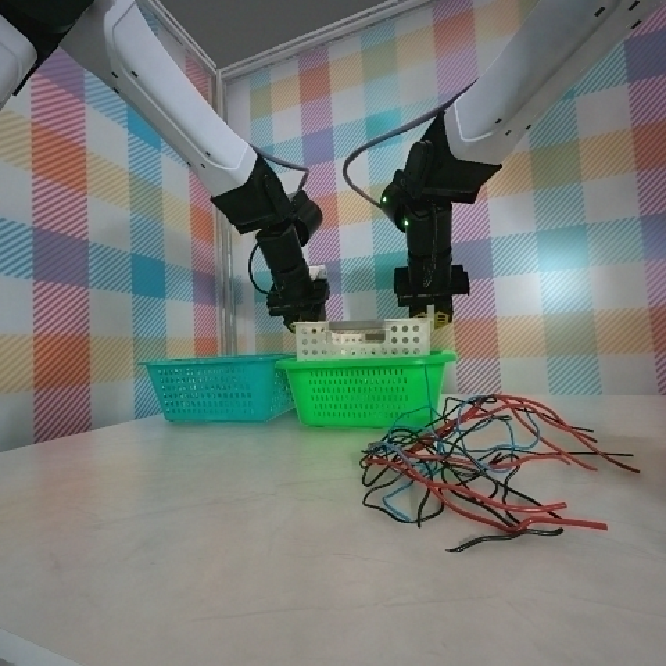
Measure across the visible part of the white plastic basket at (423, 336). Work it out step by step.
Physical size ≈ 19.5 cm
Edges: (295, 341), (430, 336)
Size in pixels = √((430 - 295)² + (341 - 336)²) = 135 px
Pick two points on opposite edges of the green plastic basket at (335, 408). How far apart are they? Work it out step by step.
Physical size ≈ 20.6 cm
Edges: (292, 396), (440, 387)
Size in pixels = √((440 - 292)² + (396 - 387)²) = 148 px
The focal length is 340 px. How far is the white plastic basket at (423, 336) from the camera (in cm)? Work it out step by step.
Depth = focal length · physical size / size in pixels = 340 · 19.5 / 135 = 49.1 cm
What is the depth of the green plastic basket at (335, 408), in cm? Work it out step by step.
Depth = focal length · physical size / size in pixels = 340 · 20.6 / 148 = 47.3 cm
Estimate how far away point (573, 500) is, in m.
0.241
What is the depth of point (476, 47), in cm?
76.3
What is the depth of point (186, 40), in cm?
85.6
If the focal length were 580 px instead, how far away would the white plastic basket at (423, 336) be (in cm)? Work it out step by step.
Depth = focal length · physical size / size in pixels = 580 · 19.5 / 135 = 83.8 cm
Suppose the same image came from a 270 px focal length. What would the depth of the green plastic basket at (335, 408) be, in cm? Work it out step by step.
Depth = focal length · physical size / size in pixels = 270 · 20.6 / 148 = 37.6 cm
